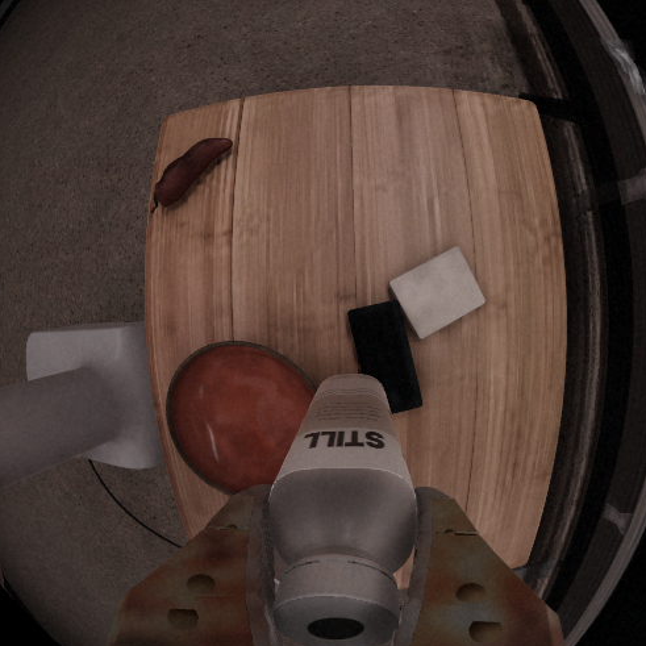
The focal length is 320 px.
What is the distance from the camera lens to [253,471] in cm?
38.7

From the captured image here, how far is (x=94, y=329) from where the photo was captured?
622 mm

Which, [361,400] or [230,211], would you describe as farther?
[230,211]

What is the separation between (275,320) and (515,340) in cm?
30.8

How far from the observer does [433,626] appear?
3.9 centimetres

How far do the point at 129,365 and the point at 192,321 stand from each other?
372 millimetres

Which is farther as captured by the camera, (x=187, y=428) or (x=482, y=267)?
(x=187, y=428)

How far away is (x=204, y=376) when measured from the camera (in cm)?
38.4

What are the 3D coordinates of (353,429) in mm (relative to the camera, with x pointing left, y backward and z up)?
(-13, -139, -49)

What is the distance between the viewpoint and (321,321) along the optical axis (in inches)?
15.02

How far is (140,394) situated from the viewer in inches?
25.25

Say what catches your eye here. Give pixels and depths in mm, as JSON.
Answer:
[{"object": "black flat box", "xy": [372, 333], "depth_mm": 349}, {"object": "cream square block", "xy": [430, 299], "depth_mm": 346}, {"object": "dark red chili pepper", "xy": [184, 171], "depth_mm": 349}]

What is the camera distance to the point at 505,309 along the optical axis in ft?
1.166

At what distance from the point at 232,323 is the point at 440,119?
15.40 inches

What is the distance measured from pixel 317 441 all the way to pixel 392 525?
0.164 feet

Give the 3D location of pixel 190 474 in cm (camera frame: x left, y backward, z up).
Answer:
(20.6, -42.0, -23.2)

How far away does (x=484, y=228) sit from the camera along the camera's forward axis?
1.152 ft

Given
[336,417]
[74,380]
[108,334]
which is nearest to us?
[336,417]
